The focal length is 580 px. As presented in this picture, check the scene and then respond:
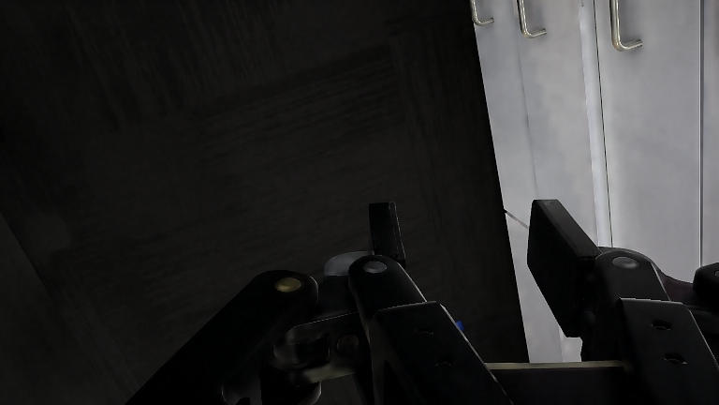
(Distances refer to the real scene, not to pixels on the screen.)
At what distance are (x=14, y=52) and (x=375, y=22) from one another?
53.1 centimetres

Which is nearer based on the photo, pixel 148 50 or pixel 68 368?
pixel 148 50

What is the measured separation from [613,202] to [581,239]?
0.61 m

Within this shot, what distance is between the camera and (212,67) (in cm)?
89.6

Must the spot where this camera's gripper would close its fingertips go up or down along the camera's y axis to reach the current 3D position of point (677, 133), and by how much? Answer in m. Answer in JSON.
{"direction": "up", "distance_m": 0.075}

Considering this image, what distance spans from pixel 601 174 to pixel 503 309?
1.986 ft

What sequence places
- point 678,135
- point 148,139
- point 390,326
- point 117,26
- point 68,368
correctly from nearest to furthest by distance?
point 390,326
point 678,135
point 117,26
point 148,139
point 68,368

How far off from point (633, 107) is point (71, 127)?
0.76m

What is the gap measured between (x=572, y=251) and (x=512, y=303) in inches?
45.76

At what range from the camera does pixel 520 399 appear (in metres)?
0.09

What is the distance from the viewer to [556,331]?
98.1cm

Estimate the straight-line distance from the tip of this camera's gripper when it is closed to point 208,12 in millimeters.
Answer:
796

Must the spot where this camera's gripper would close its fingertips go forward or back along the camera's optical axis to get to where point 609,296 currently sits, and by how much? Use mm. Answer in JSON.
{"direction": "back", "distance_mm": 59}

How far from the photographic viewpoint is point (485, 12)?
83.1cm

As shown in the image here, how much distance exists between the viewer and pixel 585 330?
131 mm

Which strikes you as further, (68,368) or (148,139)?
(68,368)

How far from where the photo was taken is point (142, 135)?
0.90 metres

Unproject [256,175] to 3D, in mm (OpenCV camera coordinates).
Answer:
(-174, -45, 977)

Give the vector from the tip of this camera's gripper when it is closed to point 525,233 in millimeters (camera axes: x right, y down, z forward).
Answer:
(245, 43, 792)

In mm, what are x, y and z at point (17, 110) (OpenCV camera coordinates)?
(-492, -133, 838)

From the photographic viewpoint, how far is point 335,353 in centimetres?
12.0

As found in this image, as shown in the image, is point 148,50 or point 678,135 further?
point 148,50

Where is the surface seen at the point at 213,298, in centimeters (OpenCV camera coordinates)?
(-25.8, 17.0, 103.5)

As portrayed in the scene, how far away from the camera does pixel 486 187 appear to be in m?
1.12

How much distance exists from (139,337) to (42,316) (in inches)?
6.16

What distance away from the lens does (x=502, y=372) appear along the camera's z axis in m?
0.10

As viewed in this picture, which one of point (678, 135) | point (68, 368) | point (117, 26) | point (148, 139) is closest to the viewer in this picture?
point (678, 135)
